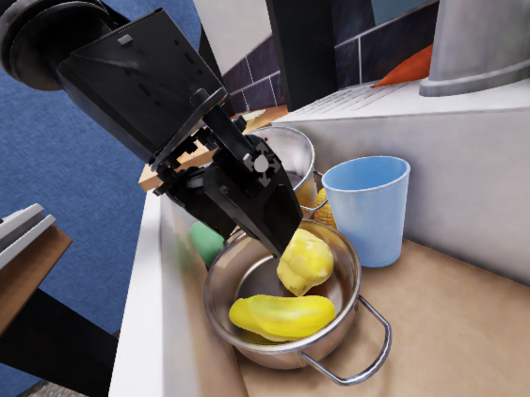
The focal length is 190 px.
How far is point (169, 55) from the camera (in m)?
0.07
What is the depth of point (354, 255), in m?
0.11
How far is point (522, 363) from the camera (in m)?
0.07
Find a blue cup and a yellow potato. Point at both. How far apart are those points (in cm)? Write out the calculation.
Blue cup: pixel (381, 205), depth ≈ 10.2 cm
Yellow potato: pixel (304, 249), depth ≈ 11.7 cm
Offset across the image ≈ 4.7 cm
Depth offset = 11.7 − 10.2 = 1.5 cm
Distance = √(offset across the image² + depth offset²) = √(4.7² + 1.5²) = 4.9 cm
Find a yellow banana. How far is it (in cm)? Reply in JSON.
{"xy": [279, 322], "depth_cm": 9.0}
